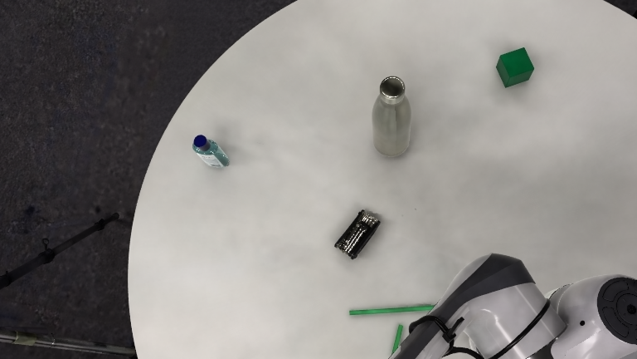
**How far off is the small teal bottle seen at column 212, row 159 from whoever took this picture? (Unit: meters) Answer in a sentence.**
The camera depth at the small teal bottle seen at column 212, row 159 is 1.14 meters.

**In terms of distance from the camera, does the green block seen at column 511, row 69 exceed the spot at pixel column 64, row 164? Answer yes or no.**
No

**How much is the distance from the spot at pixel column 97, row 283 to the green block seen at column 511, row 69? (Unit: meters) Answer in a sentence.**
The actual distance between the spot at pixel column 97, row 283 and the green block seen at column 511, row 69 is close to 1.45 meters.

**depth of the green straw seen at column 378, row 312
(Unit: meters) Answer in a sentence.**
The green straw seen at column 378, row 312 has a depth from the camera of 1.07 meters.

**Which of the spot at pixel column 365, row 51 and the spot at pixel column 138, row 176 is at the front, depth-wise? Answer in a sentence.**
Between the spot at pixel column 365, row 51 and the spot at pixel column 138, row 176, the lens is nearest to the spot at pixel column 365, row 51.

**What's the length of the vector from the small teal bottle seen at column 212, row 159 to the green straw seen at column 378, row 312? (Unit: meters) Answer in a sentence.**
The distance from the small teal bottle seen at column 212, row 159 to the green straw seen at column 378, row 312 is 0.42 meters.

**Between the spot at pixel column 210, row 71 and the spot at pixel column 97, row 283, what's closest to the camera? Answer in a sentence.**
Of the spot at pixel column 97, row 283 and the spot at pixel column 210, row 71, the one nearer the lens is the spot at pixel column 210, row 71.

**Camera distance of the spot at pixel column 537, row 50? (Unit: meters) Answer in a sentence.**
The camera sees the spot at pixel column 537, row 50 at a depth of 1.18 meters.

